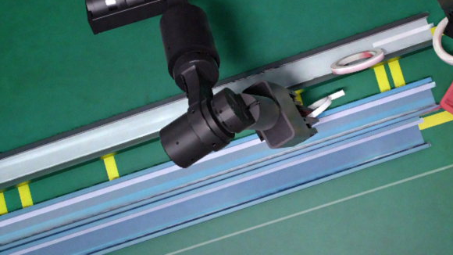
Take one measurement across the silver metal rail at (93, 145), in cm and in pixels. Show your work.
Real size: about 7.2 cm
Edge pixels: (87, 124), (98, 160)
Apparent size = sqrt((98 - 87)^2 + (160 - 124)^2) = 38 px
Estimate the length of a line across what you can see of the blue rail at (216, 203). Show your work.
Real size: about 6.2 cm
Edge pixels: (210, 183), (221, 216)
Apparent size = sqrt((221 - 210)^2 + (216 - 183)^2) = 35 px
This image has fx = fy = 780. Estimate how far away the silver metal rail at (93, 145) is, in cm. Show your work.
Distance = focal length * real size / apparent size = 780 * 7.2 / 38 = 147.8 cm
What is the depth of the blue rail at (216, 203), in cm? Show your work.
Distance = focal length * real size / apparent size = 780 * 6.2 / 35 = 138.2 cm
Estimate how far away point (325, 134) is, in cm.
148.8
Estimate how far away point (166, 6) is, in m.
1.174
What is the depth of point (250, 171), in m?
1.438
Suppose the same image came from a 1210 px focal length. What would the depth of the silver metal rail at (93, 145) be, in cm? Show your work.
Distance = focal length * real size / apparent size = 1210 * 7.2 / 38 = 229.3 cm
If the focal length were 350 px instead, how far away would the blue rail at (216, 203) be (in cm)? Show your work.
Distance = focal length * real size / apparent size = 350 * 6.2 / 35 = 62.0 cm
